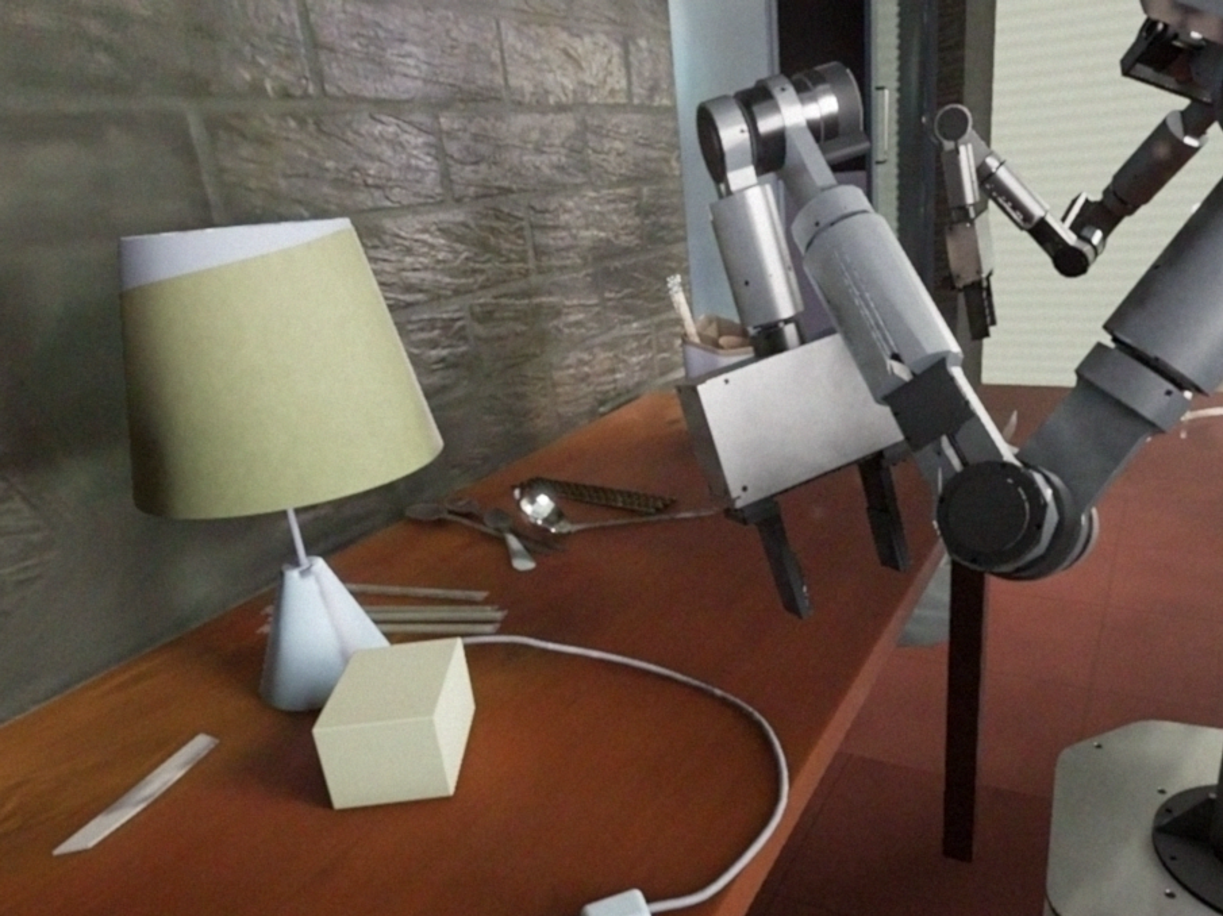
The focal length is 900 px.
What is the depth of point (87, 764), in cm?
64.2
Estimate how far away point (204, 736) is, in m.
0.657
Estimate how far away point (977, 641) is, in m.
1.343
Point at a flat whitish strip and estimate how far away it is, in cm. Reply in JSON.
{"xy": [153, 789], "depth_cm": 60.3}
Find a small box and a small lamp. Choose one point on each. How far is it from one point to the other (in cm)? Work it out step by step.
Small box: at (377, 699), depth ≈ 57.6 cm
Small lamp: at (269, 357), depth ≈ 56.7 cm
Offset across the image ≈ 22.6 cm
Depth offset = 57.6 - 56.7 = 0.9 cm
Distance = √(offset across the image² + depth offset²) = √(22.6² + 0.9²) = 22.6 cm
